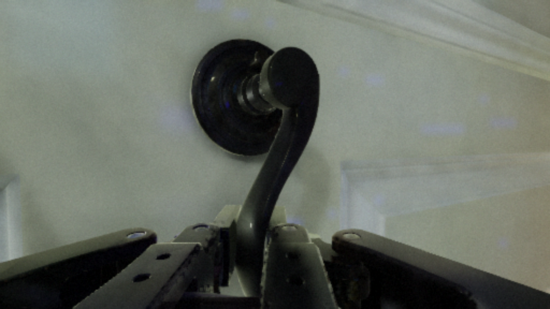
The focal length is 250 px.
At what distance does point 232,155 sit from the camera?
0.15 metres

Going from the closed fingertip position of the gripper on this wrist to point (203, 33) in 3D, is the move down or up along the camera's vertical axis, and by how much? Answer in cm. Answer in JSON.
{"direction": "up", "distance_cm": 10.1}

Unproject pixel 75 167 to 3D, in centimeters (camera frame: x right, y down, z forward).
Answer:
(-8.9, 0.6, 11.3)

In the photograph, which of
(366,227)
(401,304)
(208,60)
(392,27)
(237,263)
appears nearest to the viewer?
(401,304)

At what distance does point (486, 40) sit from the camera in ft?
1.03

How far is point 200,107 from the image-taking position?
0.427 feet

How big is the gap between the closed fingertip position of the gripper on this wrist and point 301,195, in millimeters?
51

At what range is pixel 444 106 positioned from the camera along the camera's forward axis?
0.24 metres

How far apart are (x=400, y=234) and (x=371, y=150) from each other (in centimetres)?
8.1

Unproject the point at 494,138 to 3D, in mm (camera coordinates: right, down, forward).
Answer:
(250, -18, 288)

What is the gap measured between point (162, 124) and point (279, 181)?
0.235 feet

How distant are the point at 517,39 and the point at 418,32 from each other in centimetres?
21.1

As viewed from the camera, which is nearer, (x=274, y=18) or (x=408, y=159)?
(x=274, y=18)

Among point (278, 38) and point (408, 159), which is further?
point (408, 159)

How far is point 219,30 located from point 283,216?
0.11 m

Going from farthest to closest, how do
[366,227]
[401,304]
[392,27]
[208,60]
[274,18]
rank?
[392,27] → [366,227] → [274,18] → [208,60] → [401,304]

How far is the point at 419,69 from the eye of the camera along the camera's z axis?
22.2 centimetres

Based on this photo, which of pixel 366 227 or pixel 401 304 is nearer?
pixel 401 304

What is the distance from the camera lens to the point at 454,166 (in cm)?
26.5

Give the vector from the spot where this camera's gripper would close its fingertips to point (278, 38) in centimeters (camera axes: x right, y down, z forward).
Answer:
(1.2, -10.8, 3.1)

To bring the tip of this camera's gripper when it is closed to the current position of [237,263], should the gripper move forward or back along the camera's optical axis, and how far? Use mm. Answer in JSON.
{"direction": "back", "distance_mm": 23}

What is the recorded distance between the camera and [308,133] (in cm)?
10.4

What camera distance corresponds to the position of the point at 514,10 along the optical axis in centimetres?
36.6

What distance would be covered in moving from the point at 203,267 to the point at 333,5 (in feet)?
0.70

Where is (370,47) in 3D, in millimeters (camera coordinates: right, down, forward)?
(73, -82, 194)

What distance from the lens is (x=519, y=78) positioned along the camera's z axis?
313 millimetres

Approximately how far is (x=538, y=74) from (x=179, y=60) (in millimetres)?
534
